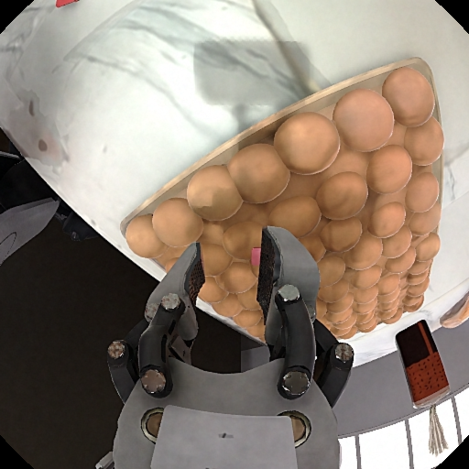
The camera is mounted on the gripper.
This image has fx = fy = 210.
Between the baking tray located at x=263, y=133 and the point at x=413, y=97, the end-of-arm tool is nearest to the baking tray located at x=263, y=133.
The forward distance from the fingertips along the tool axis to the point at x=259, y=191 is 4cm.
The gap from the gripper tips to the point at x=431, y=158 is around 18cm.
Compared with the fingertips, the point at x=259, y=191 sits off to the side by 2cm to the right.
